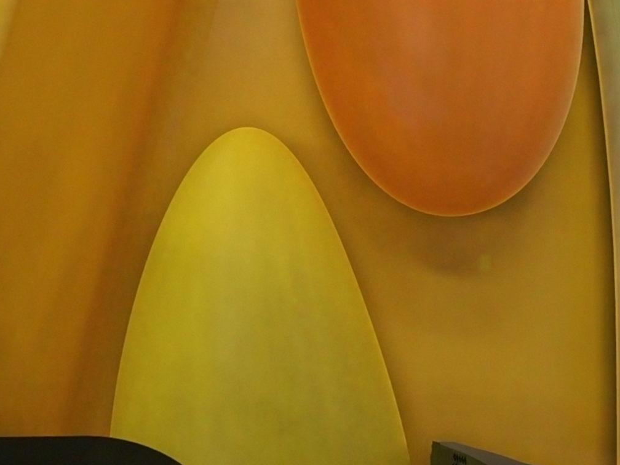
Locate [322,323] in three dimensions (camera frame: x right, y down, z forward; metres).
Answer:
(0.002, 0.015, 0.119)

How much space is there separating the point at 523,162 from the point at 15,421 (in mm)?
102

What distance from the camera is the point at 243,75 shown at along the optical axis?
0.163 meters

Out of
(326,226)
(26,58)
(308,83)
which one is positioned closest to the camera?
(26,58)

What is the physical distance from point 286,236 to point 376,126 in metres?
0.025

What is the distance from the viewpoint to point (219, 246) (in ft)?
0.394

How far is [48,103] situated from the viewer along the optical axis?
11.5cm

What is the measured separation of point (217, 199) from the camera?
0.124 m

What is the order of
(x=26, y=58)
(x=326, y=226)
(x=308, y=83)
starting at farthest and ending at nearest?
(x=308, y=83) > (x=326, y=226) > (x=26, y=58)

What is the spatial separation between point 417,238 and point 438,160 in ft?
0.134

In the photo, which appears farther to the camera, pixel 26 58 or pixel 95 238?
pixel 95 238

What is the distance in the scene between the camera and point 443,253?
16.3cm

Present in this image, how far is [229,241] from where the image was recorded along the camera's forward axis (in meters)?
0.120

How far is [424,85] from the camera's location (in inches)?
4.75

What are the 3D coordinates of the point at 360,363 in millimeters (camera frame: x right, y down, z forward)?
(9, 22, 122)

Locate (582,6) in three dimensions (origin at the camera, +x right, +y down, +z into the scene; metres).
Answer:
(0.050, -0.041, 0.132)

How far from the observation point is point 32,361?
131 millimetres

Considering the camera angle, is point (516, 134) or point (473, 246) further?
point (473, 246)

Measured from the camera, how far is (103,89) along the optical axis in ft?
0.436

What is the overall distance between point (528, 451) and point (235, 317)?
0.085 m

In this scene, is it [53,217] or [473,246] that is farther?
[473,246]

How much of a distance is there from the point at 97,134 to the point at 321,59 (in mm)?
44
